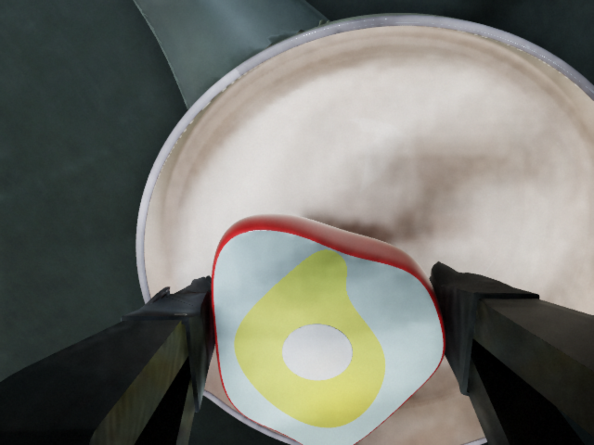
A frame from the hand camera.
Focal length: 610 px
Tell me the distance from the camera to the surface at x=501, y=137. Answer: Estimated at 0.153 m.
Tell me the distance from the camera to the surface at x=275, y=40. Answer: Estimated at 0.122 m.
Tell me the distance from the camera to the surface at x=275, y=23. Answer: Estimated at 0.121 m.
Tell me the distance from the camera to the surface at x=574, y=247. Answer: Estimated at 0.158 m.
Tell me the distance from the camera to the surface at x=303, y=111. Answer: Estimated at 0.153 m.
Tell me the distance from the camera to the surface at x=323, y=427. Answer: Estimated at 0.145 m.
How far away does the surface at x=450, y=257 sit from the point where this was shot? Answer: Estimated at 0.171 m.
